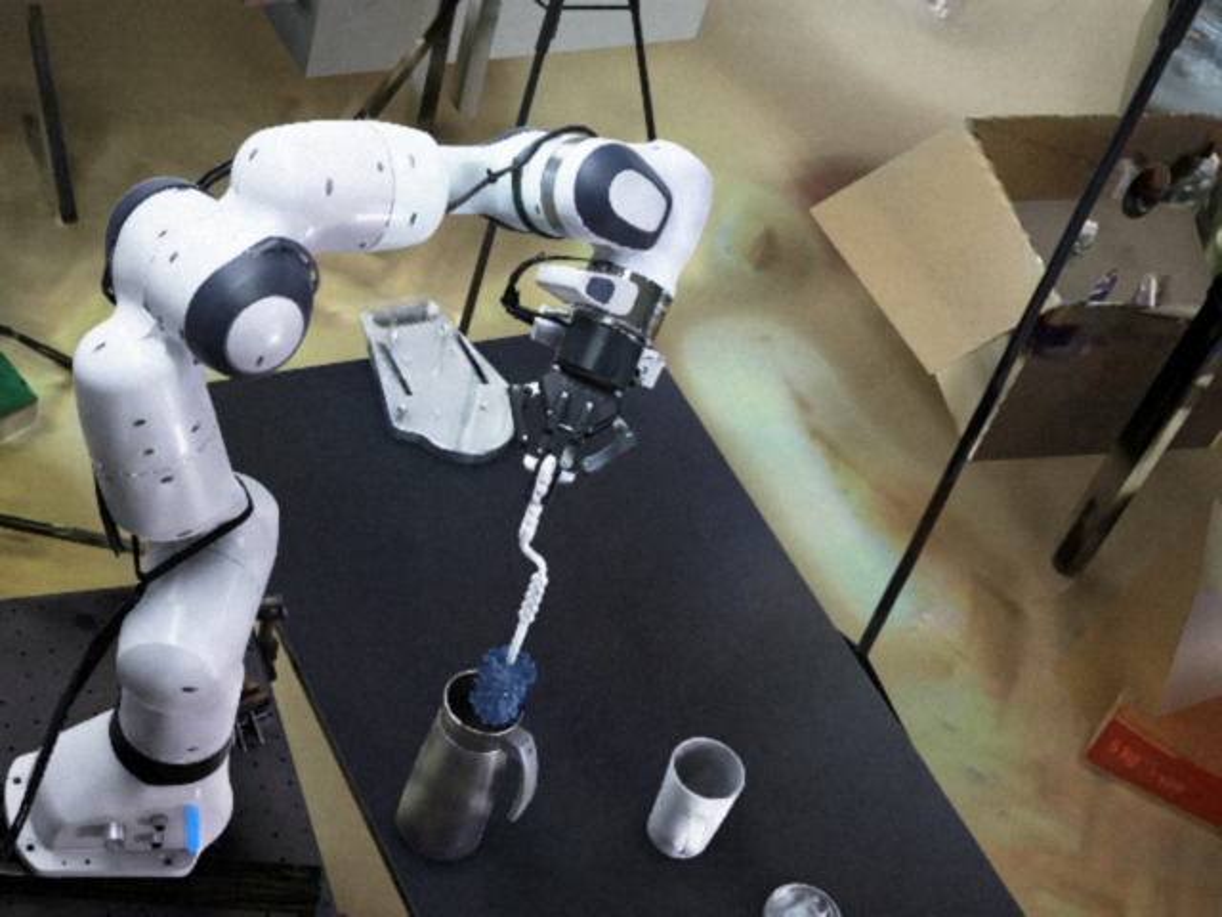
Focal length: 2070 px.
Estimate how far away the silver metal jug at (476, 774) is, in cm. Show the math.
True size ≈ 12.6 cm
Endpoints: (420, 751), (530, 797)
Size in pixels = √((530 − 420)² + (797 − 751)²) = 119 px
Depth = focal length × true size ÷ size in pixels = 2070 × 12.6 ÷ 119 = 219.2 cm
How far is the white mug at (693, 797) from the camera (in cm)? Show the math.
True size ≈ 14.5 cm
Endpoints: (665, 853), (721, 743)
Size in pixels = √((721 − 665)² + (853 − 743)²) = 123 px
Depth = focal length × true size ÷ size in pixels = 2070 × 14.5 ÷ 123 = 244.0 cm
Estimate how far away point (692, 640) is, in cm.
257.5
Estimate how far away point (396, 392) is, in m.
2.707
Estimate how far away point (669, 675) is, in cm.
252.6
